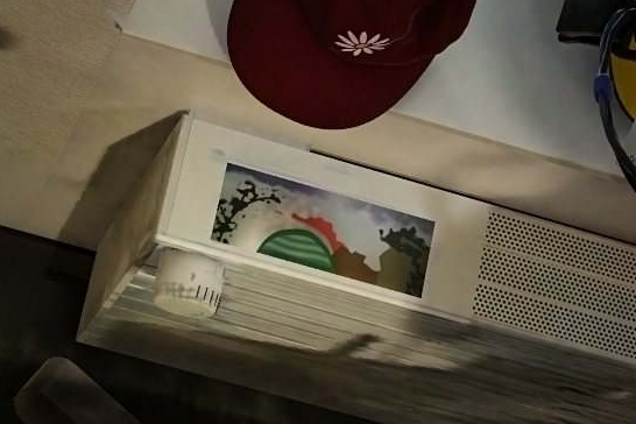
Do you know how wide the small white cylinder is? Answer: 0.06 m
Give me the range from the camera to the small white cylinder. Answer: 1.73 m
